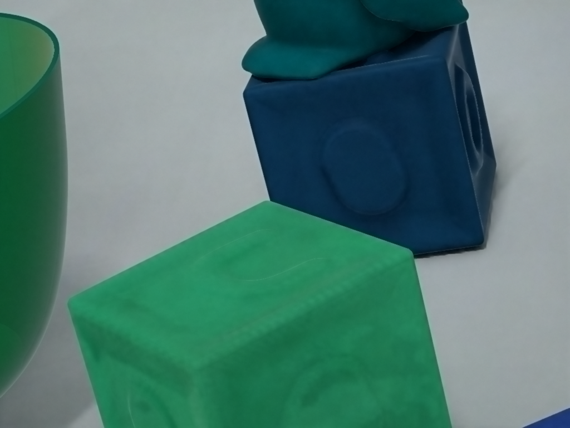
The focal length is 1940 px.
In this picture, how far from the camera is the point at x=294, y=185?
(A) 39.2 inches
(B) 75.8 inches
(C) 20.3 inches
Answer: (C) 20.3 inches
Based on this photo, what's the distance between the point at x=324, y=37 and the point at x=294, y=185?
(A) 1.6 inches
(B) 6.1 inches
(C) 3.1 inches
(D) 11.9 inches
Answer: (A) 1.6 inches
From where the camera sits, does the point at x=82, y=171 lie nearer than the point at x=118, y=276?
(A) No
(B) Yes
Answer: (A) No
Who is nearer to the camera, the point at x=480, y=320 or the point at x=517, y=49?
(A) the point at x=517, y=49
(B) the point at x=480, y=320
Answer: (B) the point at x=480, y=320
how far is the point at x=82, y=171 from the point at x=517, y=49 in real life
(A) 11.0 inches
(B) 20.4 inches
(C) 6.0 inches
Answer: (C) 6.0 inches
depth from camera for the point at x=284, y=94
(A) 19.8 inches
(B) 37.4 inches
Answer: (A) 19.8 inches
